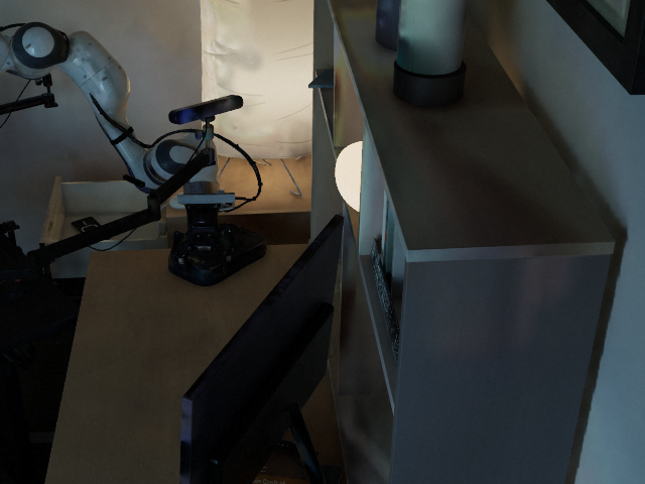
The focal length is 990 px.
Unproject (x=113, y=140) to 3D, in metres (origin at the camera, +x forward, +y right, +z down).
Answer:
(2.396, -0.505, -0.244)

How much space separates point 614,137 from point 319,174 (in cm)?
126.8

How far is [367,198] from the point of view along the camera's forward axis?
1550 mm

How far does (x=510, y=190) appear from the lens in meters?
1.246

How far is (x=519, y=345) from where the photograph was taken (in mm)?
1218

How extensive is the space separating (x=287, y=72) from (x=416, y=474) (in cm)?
156.3

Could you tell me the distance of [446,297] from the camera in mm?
1168

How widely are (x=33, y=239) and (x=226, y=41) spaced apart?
128.5 centimetres

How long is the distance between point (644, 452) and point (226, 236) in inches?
55.22

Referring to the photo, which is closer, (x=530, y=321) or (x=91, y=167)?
(x=530, y=321)

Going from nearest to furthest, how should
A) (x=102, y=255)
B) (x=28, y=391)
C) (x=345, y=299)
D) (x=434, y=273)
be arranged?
1. (x=434, y=273)
2. (x=345, y=299)
3. (x=102, y=255)
4. (x=28, y=391)

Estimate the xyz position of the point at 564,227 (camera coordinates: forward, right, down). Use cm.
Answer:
(117.2, 28.6, -1.7)

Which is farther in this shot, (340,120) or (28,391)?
(28,391)

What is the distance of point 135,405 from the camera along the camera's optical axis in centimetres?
201.2

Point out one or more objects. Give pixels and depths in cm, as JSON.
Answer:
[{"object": "computer monitor", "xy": [249, 380], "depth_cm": 150.5}]

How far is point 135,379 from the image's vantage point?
208.1 centimetres

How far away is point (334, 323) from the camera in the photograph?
2230mm

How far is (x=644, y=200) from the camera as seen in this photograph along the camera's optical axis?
1.116m
